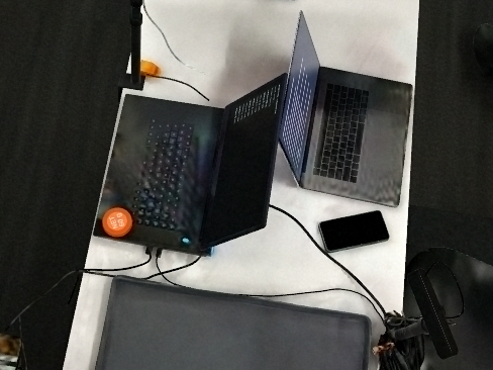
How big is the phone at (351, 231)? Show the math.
Physical span ≈ 16.7 cm
Edges: (321, 238), (385, 224)
Apparent span = sqrt((385 - 321)^2 + (238 - 224)^2) = 66 px
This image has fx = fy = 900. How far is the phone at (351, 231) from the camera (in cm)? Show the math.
Depth = focal length * physical span / apparent span = 900 * 16.7 / 66 = 227.7 cm
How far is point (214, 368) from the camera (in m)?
2.07
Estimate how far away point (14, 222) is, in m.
3.00
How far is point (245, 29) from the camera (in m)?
2.47
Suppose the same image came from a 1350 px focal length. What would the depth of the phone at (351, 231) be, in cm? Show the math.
Depth = focal length * physical span / apparent span = 1350 * 16.7 / 66 = 341.6 cm
